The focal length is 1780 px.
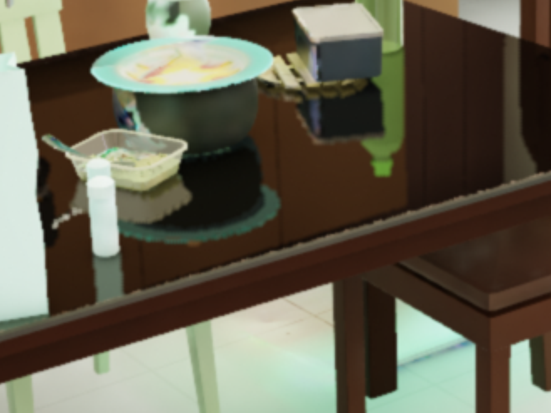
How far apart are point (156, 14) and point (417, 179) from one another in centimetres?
72.5

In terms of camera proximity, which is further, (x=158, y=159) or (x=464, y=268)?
(x=464, y=268)

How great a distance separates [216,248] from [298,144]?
1.206 ft

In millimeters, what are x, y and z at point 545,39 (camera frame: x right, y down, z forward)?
(470, -292, 3109)

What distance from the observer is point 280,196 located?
91.05 inches

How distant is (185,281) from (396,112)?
2.056 ft

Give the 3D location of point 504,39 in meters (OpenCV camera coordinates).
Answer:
(0.374, -0.273, 2.907)

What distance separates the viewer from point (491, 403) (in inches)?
107.94

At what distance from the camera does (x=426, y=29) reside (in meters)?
2.98

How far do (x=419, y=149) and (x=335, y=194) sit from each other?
19.5 cm

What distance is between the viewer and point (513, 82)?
2.70m

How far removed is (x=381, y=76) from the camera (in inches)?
108.56

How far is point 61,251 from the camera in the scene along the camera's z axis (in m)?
2.18

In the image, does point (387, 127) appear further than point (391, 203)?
Yes

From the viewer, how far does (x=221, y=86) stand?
2.40 meters

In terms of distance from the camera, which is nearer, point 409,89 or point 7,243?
point 7,243

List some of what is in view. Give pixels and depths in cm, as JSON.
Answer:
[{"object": "wooden slatted trivet", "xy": [297, 62], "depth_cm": 279.8}, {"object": "dark box", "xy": [325, 57], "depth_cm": 268.4}, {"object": "clear food container", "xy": [96, 141], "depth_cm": 244.5}, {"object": "shaker", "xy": [99, 208], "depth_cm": 212.8}, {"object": "box lid", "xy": [330, 17], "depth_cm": 277.0}]

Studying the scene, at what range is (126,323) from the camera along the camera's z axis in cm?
214.1
